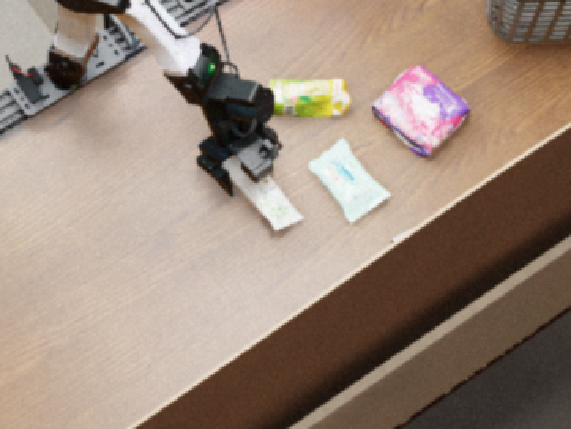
1. From the camera, how far is the light blue packet at (343, 175)? Round it.
3.6 m
2. The spot at (387, 354) — depth? Round it.
3.2 m
3. What's the depth of the yellow green drink carton at (324, 92) in this frame? Round it.
3.6 m
4. What's the range from the camera to the spot at (55, 93)? Round it.
3.6 m
5. Taking the spot at (499, 175) as the closer one, how much farther is the spot at (281, 238)? Round it.
0.8 m
6. Any idea how far the light blue packet at (343, 175) is from the spot at (55, 93)? Round it.
0.5 m
7. I'd like the distance from the camera to the spot at (382, 93). Round it.
3.7 m
